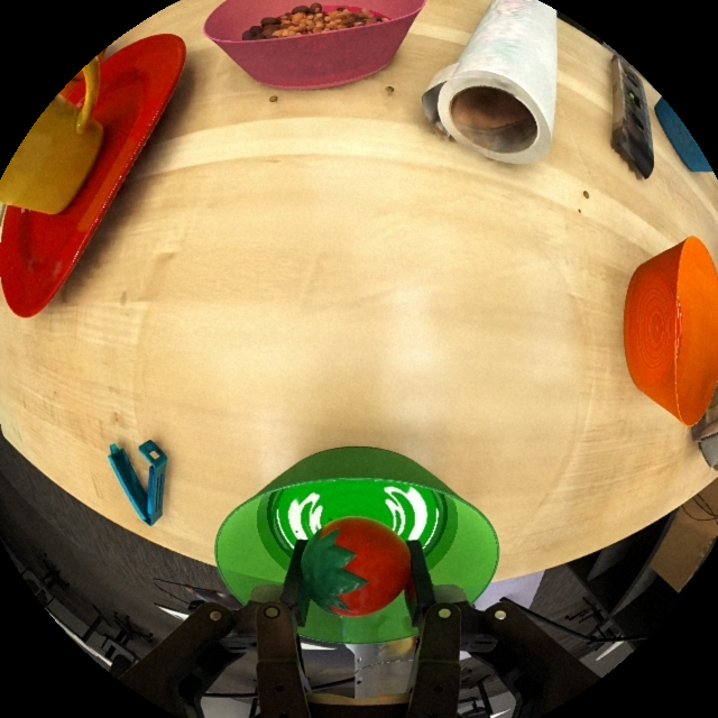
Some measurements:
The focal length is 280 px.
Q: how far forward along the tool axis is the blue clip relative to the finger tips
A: 19 millimetres.
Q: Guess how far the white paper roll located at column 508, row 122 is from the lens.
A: 94 millimetres.
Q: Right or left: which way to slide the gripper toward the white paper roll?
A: Right.
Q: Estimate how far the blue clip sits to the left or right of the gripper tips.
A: 145 millimetres left.
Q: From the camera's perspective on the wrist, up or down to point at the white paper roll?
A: Up.
